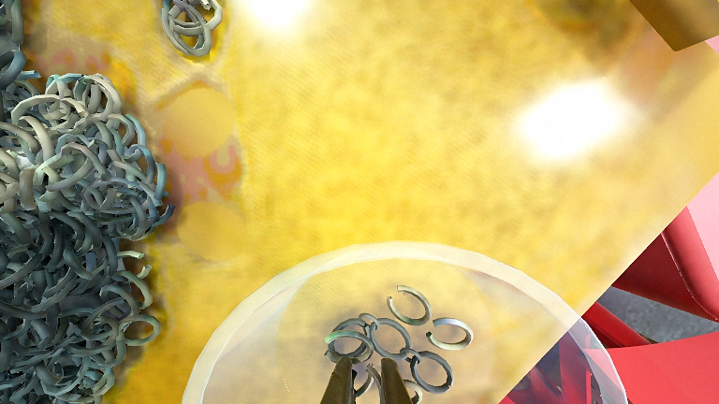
Looking through the camera, the open metal ring near (444, 319) is about 0.093 m away.
Taking depth into account, the linked grey metal rings near (398, 326) and the open metal ring near (444, 319) are 0.018 m apart.
From the viewpoint of this photo, the surface at (657, 278) is 0.248 m away.
The distance from the surface at (341, 166) to the surface at (160, 253) is 0.084 m.
The depth of the surface at (715, 118) is 0.091 m.
In the real scene, the surface at (294, 164) and the surface at (172, 377) are separated by 0.110 m, point to point.
The linked grey metal rings near (398, 326) appears at a camera distance of 0.096 m.
Looking through the camera, the surface at (160, 253) is about 0.102 m away.
